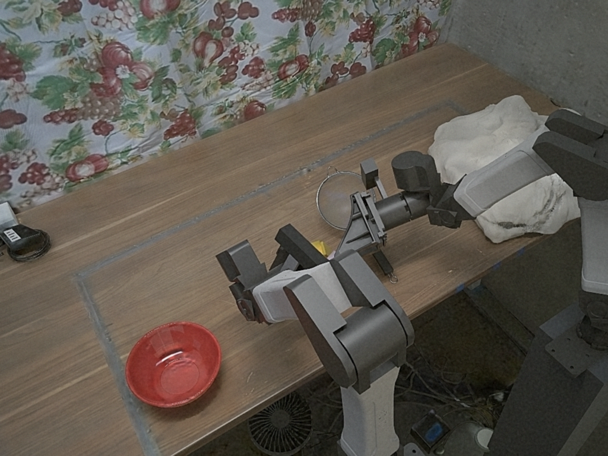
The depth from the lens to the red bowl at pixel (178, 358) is 1.03 m.
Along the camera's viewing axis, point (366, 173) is 1.03 m out.
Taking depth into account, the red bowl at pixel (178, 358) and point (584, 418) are 0.77 m apart.
